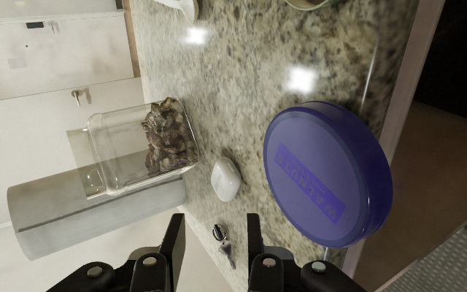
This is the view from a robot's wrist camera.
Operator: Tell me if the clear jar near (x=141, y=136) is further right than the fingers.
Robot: no
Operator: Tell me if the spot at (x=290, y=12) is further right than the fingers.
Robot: yes
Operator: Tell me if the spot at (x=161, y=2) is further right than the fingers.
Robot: no
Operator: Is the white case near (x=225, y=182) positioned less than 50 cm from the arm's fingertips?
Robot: yes
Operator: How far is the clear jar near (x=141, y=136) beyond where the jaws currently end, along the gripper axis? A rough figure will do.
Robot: 28 cm
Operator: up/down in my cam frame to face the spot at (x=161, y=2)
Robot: up
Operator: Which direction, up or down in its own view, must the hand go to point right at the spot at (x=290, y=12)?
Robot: up
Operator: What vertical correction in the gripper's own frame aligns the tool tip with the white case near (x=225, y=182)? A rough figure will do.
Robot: down: 5 cm
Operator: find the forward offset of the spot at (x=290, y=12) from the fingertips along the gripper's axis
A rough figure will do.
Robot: 11 cm
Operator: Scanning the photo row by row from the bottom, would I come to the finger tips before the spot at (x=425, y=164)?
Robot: yes
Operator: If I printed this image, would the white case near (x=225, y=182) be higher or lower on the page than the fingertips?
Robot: higher
